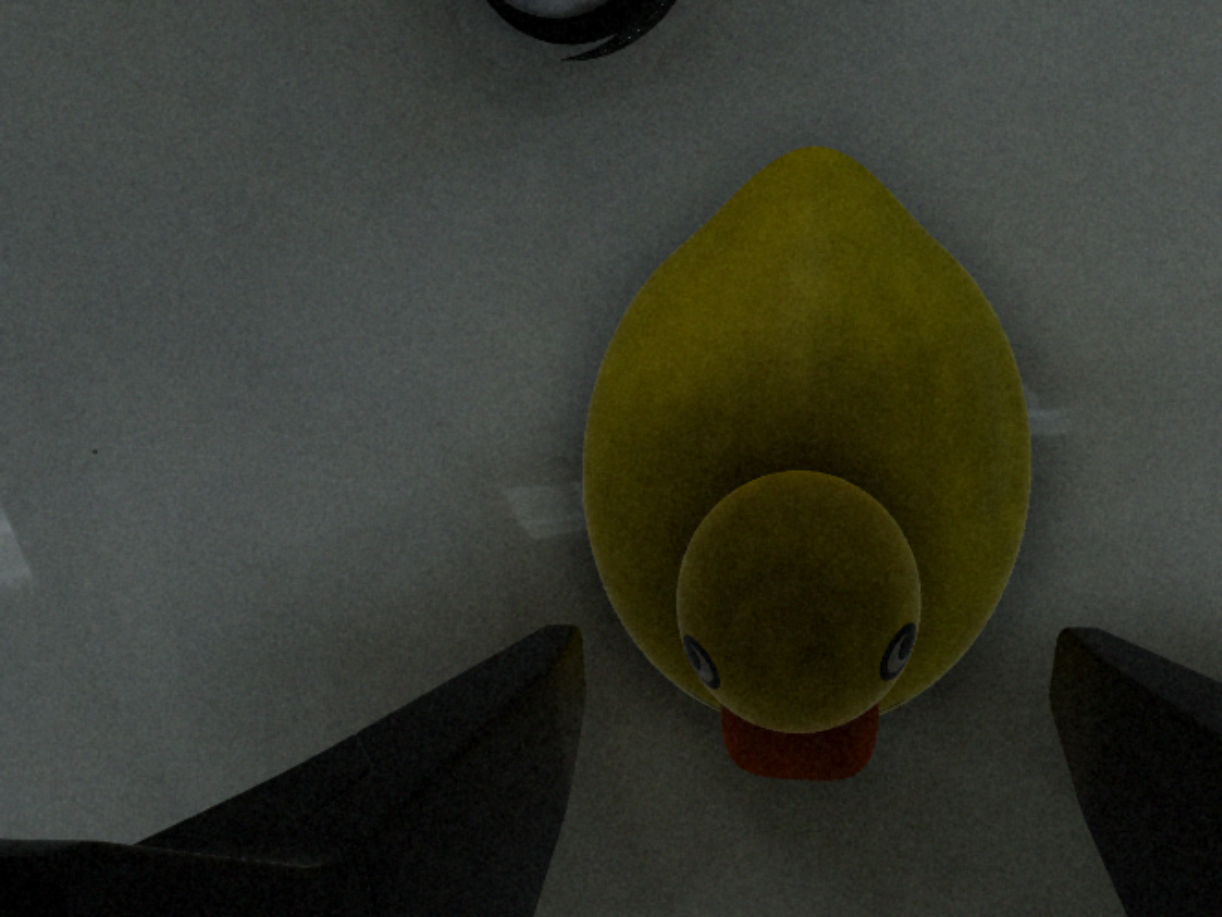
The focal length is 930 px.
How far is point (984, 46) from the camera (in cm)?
16.7
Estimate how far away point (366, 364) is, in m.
0.174
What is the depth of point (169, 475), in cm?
17.6
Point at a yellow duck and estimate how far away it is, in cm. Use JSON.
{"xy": [774, 557], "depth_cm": 10.9}
